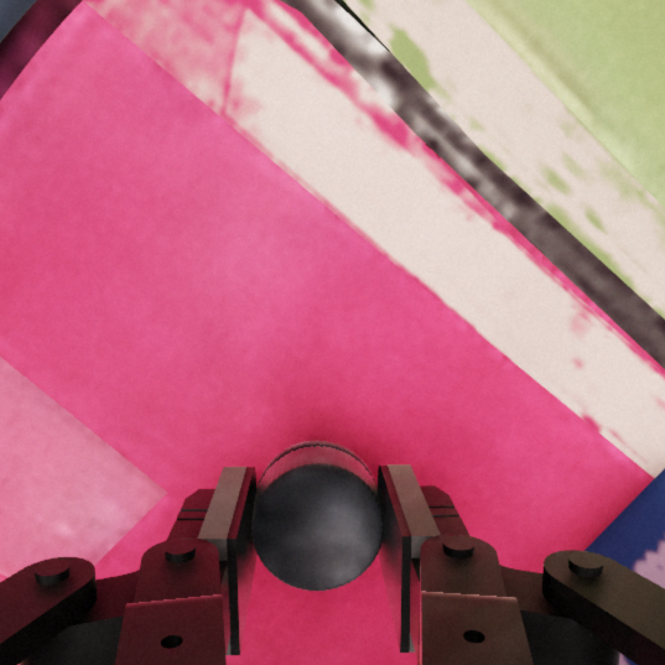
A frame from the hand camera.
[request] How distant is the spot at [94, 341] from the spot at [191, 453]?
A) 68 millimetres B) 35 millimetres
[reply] B) 35 millimetres
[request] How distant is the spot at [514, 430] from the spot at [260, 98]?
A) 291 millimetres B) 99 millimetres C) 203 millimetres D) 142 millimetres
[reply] B) 99 millimetres
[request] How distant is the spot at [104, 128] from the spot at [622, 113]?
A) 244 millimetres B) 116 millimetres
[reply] B) 116 millimetres
